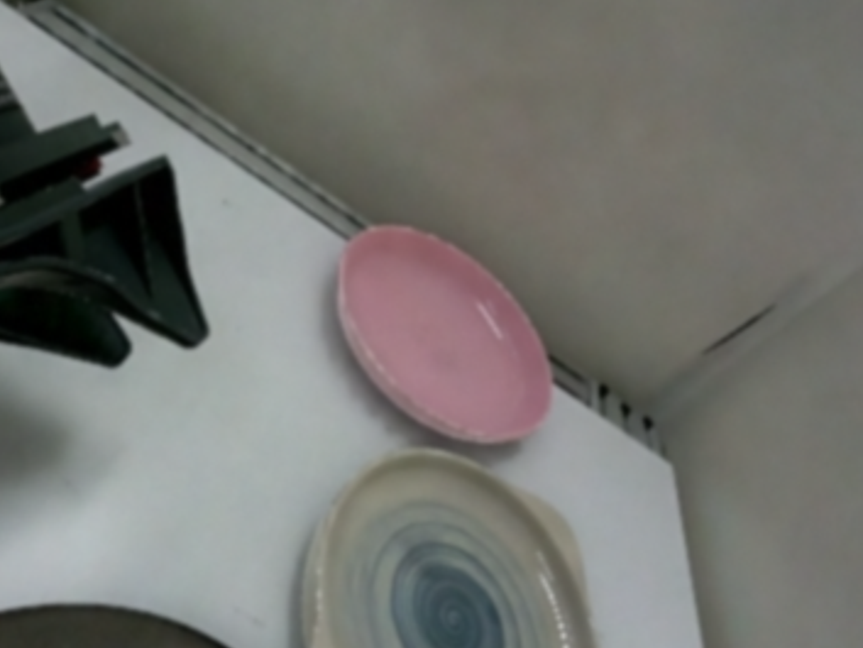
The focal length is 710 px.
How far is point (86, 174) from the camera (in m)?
0.283
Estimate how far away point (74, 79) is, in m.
0.516
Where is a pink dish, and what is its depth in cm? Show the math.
Location: (443, 353)
Opposite edges: (347, 243), (535, 431)
Span in pixels = √((535 - 347)² + (431 - 243)²) = 266 px
Actual span ≈ 19.8 cm
Depth = focal length × actual span / span in pixels = 710 × 19.8 / 266 = 52.8 cm
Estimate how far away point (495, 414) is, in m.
0.542
